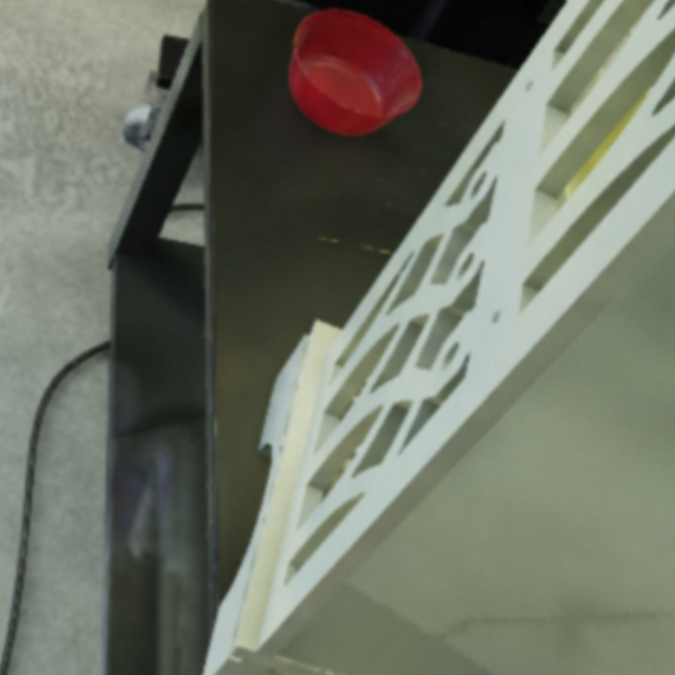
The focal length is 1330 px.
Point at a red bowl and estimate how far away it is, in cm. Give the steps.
Pixel: (355, 66)
Edge pixels: (299, 24), (393, 118)
Apparent span = sqrt((393 - 299)^2 + (118 - 24)^2) = 133 px
Physical span ≈ 11.7 cm
Depth = focal length * physical span / apparent span = 1330 * 11.7 / 133 = 117.0 cm
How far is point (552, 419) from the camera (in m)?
0.574
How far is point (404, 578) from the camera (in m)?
0.709
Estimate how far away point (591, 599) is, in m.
0.701
